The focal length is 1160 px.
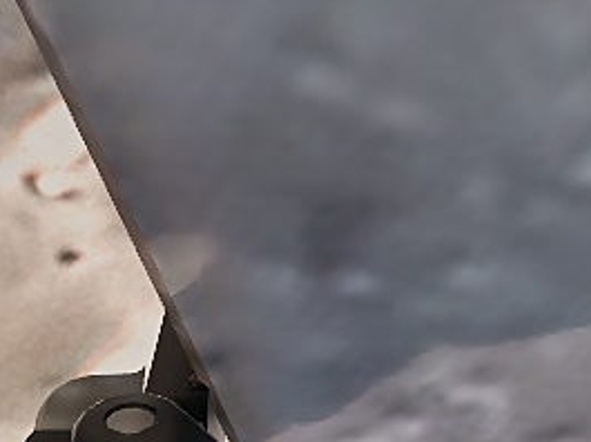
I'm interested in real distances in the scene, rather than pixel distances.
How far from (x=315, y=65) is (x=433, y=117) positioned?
1.3 cm

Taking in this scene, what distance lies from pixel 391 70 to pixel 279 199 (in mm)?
17

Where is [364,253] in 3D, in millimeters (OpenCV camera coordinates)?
(7, 3, 113)

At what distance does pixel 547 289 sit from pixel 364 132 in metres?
0.032

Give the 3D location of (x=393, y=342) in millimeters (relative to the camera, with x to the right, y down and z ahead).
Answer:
(10, 13, 124)

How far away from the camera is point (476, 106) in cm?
10.3

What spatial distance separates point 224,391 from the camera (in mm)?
124

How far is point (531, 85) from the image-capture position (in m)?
0.103

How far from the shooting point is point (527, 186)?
111 millimetres

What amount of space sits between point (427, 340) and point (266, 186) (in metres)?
0.030

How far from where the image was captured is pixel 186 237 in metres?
0.108

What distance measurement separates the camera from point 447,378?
0.425ft

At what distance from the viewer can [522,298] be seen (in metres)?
0.123

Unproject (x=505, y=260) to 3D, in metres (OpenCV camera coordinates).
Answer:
(0.021, 0.004, 0.118)

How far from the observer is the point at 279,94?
9.8cm

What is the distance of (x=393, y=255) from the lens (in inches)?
4.50
